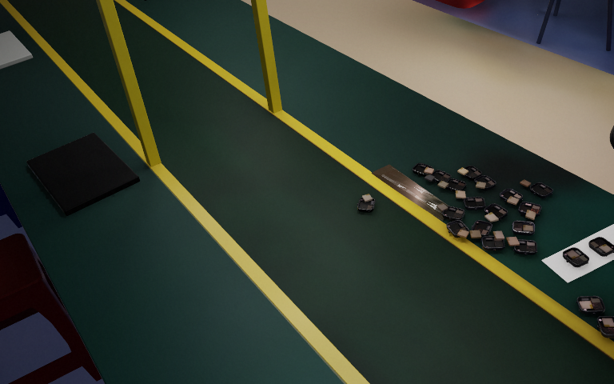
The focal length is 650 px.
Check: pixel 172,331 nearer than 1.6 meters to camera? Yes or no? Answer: yes
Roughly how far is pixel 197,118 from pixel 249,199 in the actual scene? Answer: 0.44 meters
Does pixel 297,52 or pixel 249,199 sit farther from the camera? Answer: pixel 297,52
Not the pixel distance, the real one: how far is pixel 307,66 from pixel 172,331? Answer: 1.09 meters
